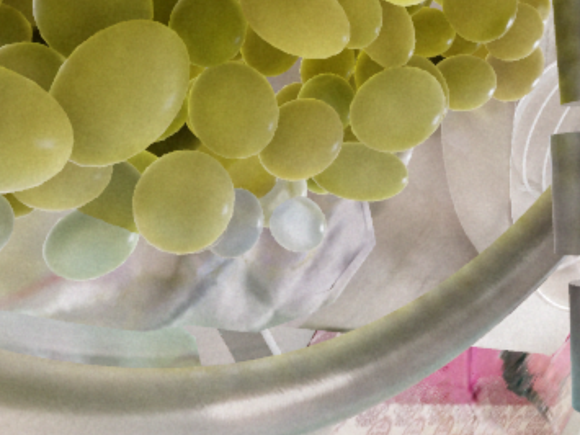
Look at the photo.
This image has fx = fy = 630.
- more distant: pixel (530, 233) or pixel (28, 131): pixel (530, 233)
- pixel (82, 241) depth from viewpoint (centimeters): 13
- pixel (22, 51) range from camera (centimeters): 12
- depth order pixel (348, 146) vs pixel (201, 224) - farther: pixel (348, 146)
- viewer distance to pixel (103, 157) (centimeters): 11
